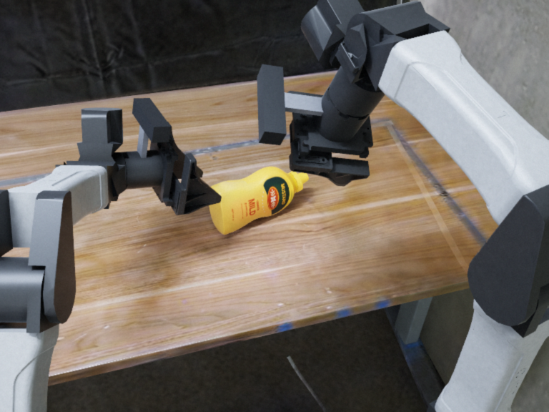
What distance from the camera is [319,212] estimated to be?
3.573ft

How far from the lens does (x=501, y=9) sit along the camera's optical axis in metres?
1.234

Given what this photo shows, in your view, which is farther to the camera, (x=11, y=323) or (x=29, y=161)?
(x=29, y=161)

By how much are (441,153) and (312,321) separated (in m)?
0.537

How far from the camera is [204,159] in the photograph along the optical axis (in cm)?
120.0

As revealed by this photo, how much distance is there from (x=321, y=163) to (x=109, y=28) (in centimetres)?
79.2

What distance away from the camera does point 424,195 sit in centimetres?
113.6

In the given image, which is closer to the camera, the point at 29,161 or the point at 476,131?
the point at 476,131

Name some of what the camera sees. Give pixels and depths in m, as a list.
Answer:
- yellow mustard bottle (252, 195): 1.009 m

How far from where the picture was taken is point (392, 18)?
0.525 m

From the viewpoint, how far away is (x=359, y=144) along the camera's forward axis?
2.240ft

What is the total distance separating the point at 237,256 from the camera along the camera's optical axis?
999mm

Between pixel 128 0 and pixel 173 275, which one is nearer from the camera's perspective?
pixel 173 275

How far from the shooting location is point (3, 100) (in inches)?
50.87

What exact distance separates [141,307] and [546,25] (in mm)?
931

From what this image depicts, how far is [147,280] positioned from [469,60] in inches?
36.93

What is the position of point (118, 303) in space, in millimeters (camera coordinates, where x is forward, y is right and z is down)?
(914, -251, 157)

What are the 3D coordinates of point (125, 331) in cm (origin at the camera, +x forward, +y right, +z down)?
(87.5, -23.0, 19.3)
